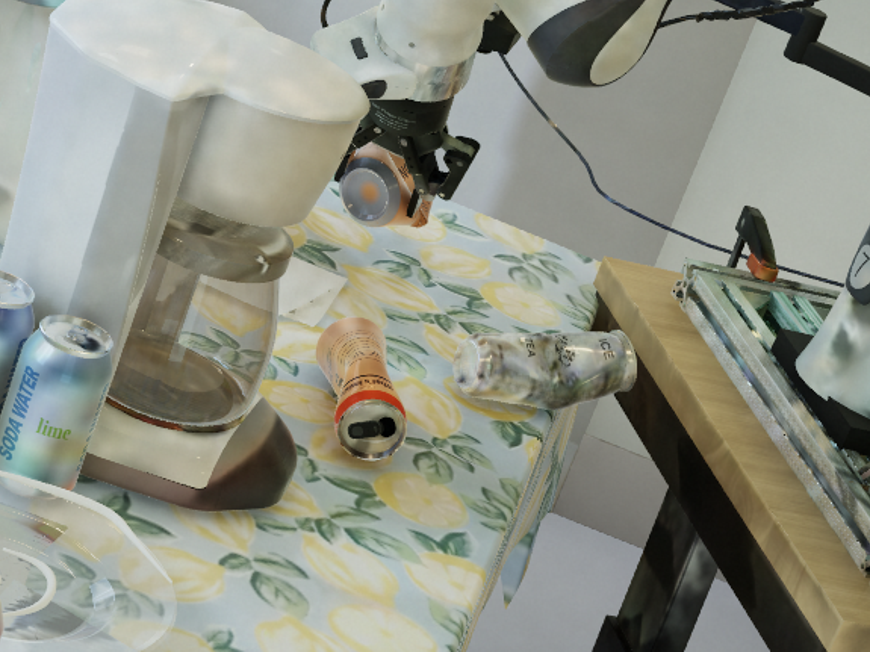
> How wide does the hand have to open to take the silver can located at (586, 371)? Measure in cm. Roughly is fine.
6
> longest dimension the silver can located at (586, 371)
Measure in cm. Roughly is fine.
16
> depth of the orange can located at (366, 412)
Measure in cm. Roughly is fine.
234
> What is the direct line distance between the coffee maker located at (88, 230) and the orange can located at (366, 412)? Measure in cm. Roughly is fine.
32
